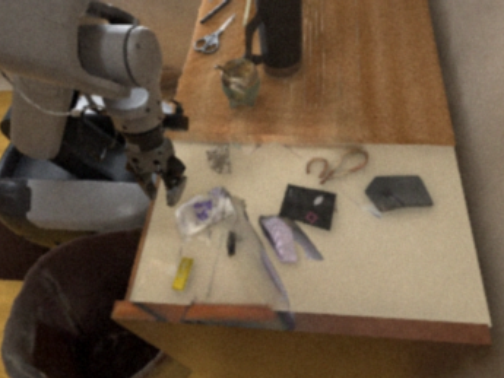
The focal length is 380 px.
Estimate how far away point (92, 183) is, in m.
1.260
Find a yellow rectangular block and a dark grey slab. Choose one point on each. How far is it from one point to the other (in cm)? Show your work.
Yellow rectangular block: pixel (187, 266), depth ≈ 65.8 cm
Dark grey slab: pixel (408, 190), depth ≈ 68.8 cm
Difference in the image plane ≈ 42.0 cm
Depth difference = 68.8 - 65.8 = 3.0 cm
Distance = sqrt(difference in the image plane^2 + depth difference^2) = sqrt(42.0^2 + 3.0^2) = 42.1 cm
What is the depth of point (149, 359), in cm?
131.7
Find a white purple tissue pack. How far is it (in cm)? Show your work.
Position in the image: (219, 209)
Opposite edges: (176, 225), (229, 198)
Span in the image = sqrt((229 - 176)^2 + (225 - 198)^2) = 59 px
True span ≈ 11.2 cm
Depth = focal length * true span / span in the image = 380 * 11.2 / 59 = 72.1 cm
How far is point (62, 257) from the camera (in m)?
1.188
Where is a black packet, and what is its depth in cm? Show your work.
Position in the image: (308, 203)
Opposite edges: (283, 200), (332, 212)
Span in the image = sqrt((332 - 283)^2 + (212 - 200)^2) = 50 px
True span ≈ 9.6 cm
Depth = focal length * true span / span in the image = 380 * 9.6 / 50 = 73.0 cm
